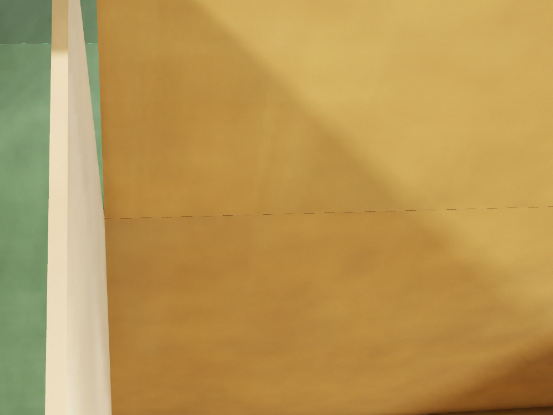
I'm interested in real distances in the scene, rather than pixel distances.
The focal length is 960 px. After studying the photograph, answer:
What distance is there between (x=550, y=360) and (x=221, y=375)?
0.306 meters

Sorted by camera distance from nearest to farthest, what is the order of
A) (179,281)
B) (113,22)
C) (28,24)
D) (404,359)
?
(113,22)
(179,281)
(404,359)
(28,24)

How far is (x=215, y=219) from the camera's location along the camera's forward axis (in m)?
0.611

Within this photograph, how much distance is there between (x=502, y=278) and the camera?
28.87 inches

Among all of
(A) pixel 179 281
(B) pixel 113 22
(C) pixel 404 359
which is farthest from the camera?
(C) pixel 404 359

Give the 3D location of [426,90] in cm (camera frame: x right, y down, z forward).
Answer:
(8.2, -6.4, 52.8)

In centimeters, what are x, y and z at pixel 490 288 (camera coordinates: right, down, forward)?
(16.5, 6.2, 74.6)

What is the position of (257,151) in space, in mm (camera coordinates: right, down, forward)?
(-11, -33, 556)

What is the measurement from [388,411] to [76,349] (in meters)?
0.697

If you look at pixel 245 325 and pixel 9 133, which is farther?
pixel 9 133

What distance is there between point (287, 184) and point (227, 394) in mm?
354

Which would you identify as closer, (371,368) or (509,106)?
(509,106)

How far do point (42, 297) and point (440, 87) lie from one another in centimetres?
60.9

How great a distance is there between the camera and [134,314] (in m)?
0.718

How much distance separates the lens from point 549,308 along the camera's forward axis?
0.792 meters

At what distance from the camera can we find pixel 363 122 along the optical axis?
545 mm

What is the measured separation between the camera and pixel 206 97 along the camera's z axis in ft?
1.678

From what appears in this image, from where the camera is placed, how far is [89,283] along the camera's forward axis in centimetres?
40.8

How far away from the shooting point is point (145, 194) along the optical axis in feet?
1.898

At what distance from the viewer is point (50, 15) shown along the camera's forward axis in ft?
3.980

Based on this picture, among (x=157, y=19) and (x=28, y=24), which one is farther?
(x=28, y=24)

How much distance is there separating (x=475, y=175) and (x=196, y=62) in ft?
0.683

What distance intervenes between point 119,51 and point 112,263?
0.209m
